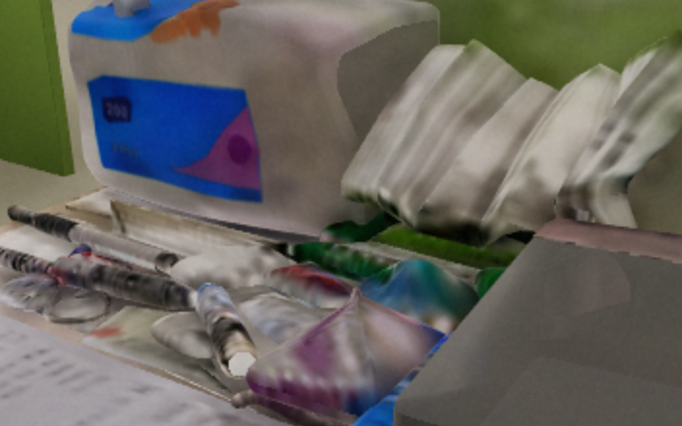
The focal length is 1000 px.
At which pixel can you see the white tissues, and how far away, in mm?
(481, 165), 463 mm

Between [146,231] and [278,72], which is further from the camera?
[146,231]

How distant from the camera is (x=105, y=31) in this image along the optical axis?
0.565 m

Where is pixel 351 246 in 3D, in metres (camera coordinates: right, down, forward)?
(0.005, 0.017, 0.491)

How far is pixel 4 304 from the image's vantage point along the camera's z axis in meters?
0.480

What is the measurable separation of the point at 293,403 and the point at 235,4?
0.225 meters

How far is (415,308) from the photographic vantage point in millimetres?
437

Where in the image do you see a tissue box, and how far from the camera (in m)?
(214, 64), 0.521 m

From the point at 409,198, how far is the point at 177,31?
166mm

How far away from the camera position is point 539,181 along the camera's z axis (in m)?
0.432

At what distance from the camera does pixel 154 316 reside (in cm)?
46.7

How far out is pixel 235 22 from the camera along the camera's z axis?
50.2 centimetres

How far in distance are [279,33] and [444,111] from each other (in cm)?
8.8

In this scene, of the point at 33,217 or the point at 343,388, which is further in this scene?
the point at 33,217

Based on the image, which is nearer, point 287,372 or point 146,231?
point 287,372

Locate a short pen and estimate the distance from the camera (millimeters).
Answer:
[28,264], 509 millimeters

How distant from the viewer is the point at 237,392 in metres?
0.409

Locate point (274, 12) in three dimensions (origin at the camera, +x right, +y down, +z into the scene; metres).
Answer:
(-0.033, -0.099, 0.499)

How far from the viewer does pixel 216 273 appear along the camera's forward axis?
0.481 meters

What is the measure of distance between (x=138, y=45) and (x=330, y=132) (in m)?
0.127
